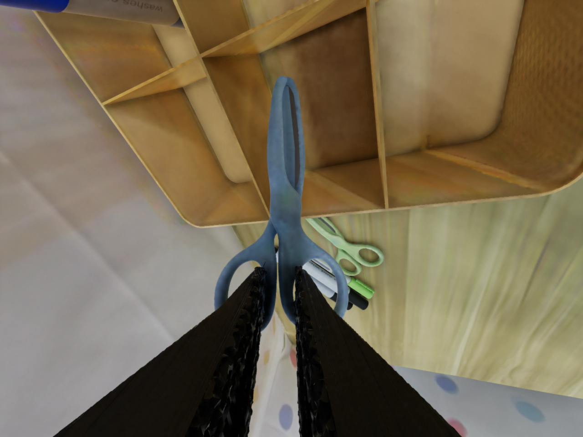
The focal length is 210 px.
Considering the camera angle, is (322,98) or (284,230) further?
(322,98)

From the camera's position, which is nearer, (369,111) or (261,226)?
(369,111)

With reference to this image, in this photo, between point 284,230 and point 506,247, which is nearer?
point 284,230

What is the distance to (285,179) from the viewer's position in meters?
0.103

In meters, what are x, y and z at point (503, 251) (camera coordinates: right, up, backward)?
(0.213, -0.034, -0.217)

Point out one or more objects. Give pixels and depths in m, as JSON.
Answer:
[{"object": "green scissors", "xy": [318, 223], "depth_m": 0.249}, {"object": "blue scissors", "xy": [283, 150], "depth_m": 0.106}]

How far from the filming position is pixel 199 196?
0.687 feet

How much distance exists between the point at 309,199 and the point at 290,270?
0.085 meters

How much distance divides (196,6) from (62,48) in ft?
0.284

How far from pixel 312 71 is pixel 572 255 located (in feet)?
0.950

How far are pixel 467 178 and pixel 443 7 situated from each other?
4.11 inches

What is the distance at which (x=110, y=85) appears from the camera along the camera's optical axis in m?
0.146

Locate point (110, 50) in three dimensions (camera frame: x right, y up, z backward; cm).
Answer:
(-12.4, 11.5, -14.7)

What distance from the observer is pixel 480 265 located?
0.232 meters

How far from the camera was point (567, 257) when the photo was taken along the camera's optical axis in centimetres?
20.3

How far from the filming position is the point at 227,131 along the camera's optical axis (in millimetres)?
215

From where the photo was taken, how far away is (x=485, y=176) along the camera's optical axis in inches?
5.10

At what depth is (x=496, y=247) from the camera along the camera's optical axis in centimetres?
21.6
